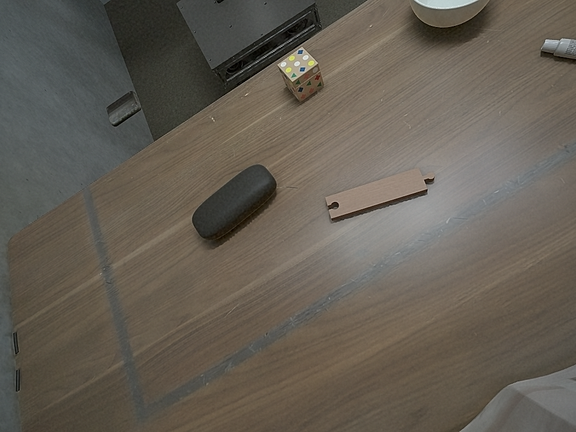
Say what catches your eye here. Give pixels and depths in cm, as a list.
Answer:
- black glasses case (240, 197): 55.3 cm
- white toothpaste tube (567, 51): 50.3 cm
- wooden puzzle cube (307, 73): 59.4 cm

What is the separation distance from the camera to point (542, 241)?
44.0cm

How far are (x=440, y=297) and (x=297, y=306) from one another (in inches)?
7.87

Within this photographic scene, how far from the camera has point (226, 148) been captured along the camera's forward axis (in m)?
0.655

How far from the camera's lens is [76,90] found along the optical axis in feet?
4.740

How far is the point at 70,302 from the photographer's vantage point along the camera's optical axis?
63.6cm

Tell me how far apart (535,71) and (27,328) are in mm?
996

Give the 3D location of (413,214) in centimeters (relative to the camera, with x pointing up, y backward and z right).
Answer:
(0.3, -50.3, 18.7)

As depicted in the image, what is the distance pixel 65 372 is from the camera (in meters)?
0.586

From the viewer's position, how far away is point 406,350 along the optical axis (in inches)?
17.43

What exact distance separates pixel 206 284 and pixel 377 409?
1.031 feet

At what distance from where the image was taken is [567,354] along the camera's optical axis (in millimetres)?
393

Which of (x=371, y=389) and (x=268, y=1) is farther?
(x=268, y=1)

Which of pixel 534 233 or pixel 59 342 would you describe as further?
pixel 59 342

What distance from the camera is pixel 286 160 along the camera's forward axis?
60.3 cm

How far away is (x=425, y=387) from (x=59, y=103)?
1.477 meters

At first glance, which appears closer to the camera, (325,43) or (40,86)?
(325,43)

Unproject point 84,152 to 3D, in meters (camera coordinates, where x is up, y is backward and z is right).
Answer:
(0.234, -1.230, -0.746)
